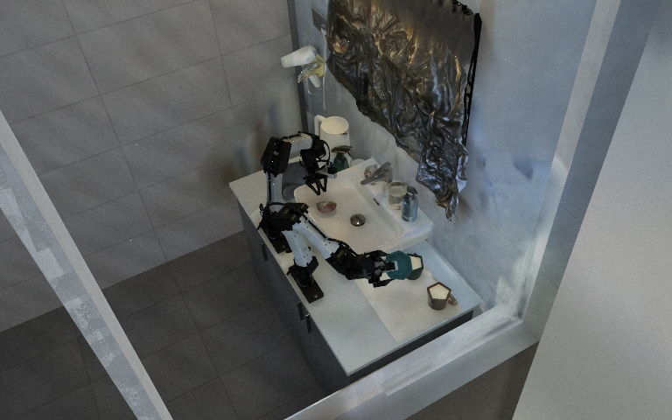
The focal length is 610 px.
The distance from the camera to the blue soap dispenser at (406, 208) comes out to 248cm.
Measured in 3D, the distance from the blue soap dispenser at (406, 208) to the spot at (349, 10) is 81cm.
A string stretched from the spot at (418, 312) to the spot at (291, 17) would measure 159cm.
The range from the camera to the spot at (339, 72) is 276cm.
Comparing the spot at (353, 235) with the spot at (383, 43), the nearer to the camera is the spot at (383, 43).
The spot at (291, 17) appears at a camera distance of 299cm.
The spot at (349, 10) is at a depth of 234cm.
